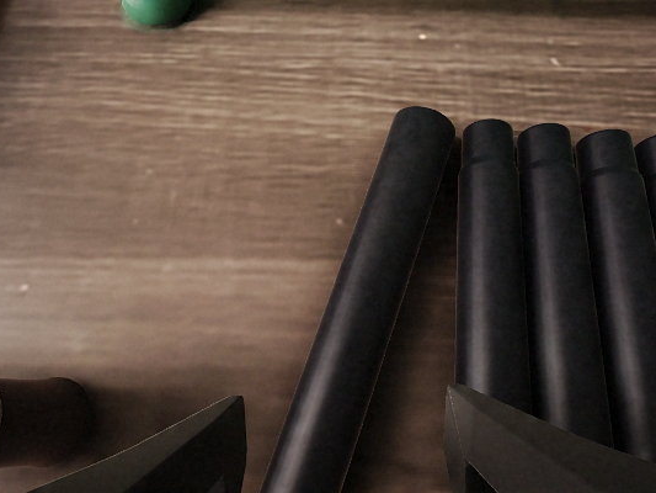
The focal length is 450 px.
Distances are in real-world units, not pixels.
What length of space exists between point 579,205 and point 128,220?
165mm

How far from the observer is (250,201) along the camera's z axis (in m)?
0.176

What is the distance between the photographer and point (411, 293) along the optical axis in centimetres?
16.2

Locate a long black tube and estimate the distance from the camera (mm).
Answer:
(334, 362), 131 mm

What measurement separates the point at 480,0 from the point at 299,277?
159 mm

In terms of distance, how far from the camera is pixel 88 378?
155 mm

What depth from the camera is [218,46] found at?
0.667 feet

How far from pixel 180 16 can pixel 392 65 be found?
0.333ft

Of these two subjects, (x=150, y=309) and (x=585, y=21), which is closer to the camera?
(x=150, y=309)

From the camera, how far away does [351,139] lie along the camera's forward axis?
18.5 centimetres

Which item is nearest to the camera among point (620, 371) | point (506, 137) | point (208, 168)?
point (620, 371)

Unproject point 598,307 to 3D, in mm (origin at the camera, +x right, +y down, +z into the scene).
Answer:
(89, 20, 145)

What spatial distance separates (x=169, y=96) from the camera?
0.194m

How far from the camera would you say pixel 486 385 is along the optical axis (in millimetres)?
129

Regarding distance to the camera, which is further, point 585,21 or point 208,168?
point 585,21

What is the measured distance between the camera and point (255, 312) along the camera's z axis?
16.1cm

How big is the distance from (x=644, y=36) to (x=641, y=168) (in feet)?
0.263

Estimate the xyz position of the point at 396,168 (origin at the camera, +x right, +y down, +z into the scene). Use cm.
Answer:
(2.4, -2.7, 15.2)
